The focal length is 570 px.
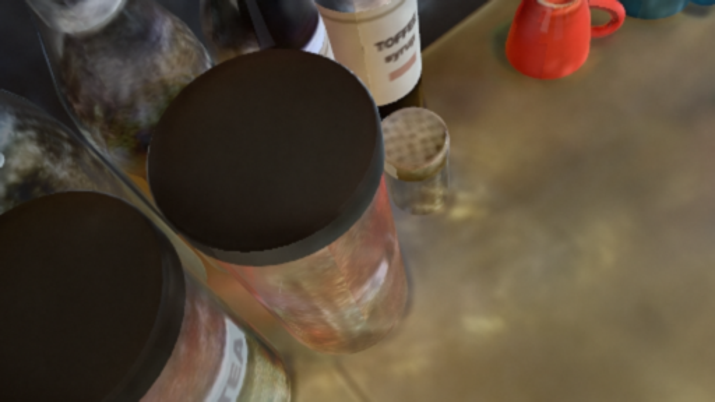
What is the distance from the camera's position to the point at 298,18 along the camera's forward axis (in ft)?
0.903

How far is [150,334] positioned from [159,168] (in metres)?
0.065

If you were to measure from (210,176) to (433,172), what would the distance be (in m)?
0.167

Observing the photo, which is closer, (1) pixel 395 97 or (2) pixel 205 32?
(2) pixel 205 32

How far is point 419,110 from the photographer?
0.354 metres

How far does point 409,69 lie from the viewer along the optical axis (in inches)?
14.24

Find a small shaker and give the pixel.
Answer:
(437, 191)

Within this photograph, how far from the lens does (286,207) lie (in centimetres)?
20.2

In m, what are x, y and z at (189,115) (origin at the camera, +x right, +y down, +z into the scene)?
(-0.068, -0.035, 0.229)

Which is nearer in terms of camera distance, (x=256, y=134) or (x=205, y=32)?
(x=256, y=134)

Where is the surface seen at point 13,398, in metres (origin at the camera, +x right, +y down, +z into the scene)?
(-0.111, 0.064, 0.183)

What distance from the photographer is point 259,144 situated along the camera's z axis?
0.712 feet

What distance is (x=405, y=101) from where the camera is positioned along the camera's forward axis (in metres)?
0.385

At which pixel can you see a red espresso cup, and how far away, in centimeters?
(546,39), 40.7 centimeters

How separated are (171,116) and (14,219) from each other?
0.070 metres

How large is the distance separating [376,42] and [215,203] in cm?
16.2

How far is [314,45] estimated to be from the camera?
0.956 feet

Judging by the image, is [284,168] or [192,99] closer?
[284,168]

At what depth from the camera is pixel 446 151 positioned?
342mm
